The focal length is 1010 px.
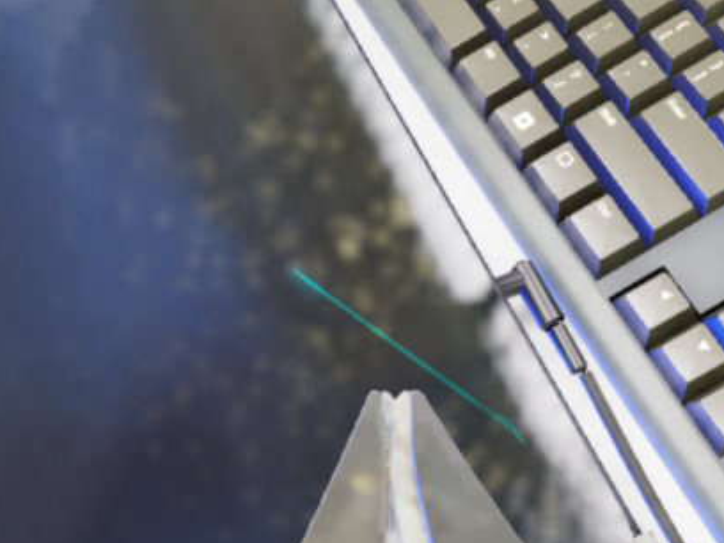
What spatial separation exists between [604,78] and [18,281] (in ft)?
0.893

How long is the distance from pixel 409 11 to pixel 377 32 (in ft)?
0.047

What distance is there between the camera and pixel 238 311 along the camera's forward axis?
140mm

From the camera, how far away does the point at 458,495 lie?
0.079 metres

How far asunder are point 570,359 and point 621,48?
0.110 metres

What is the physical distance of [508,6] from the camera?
0.355m

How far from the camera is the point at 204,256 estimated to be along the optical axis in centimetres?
14.1

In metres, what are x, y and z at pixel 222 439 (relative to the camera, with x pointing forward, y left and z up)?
(0.118, 0.016, -0.020)

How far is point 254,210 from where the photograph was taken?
6.55 inches

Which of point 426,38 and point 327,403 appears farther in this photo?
point 426,38

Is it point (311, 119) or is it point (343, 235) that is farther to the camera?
point (311, 119)

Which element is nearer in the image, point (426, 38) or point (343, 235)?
point (343, 235)

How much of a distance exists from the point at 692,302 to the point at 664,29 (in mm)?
94

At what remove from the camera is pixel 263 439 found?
126 mm

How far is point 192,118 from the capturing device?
0.167 m

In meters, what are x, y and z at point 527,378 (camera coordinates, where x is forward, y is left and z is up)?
(0.265, -0.043, -0.028)

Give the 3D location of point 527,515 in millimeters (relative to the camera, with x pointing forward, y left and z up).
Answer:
(197, -32, -47)

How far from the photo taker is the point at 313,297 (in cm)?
16.6

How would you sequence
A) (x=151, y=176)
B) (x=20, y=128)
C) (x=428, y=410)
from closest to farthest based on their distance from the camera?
(x=428, y=410) → (x=20, y=128) → (x=151, y=176)

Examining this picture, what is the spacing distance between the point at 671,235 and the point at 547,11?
3.67 inches

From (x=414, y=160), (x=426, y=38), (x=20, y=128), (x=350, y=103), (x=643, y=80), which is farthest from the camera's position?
(x=426, y=38)

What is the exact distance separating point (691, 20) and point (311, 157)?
0.600ft

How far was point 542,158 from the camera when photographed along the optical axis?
331 millimetres
